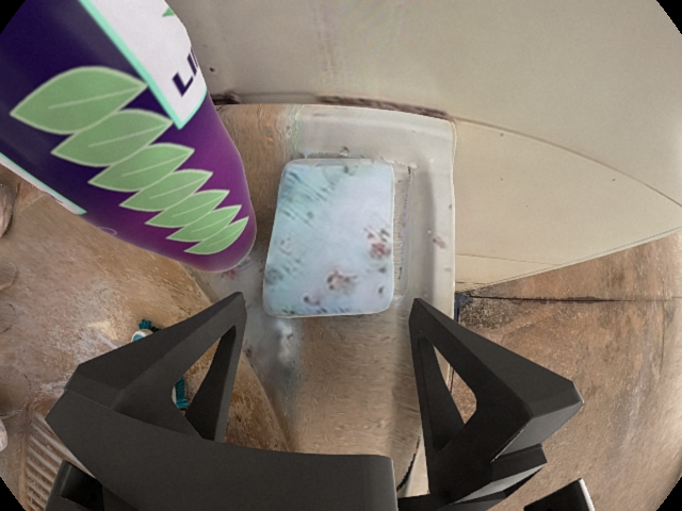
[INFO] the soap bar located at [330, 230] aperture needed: 0.055 m.
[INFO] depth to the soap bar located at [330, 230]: 0.123 m.
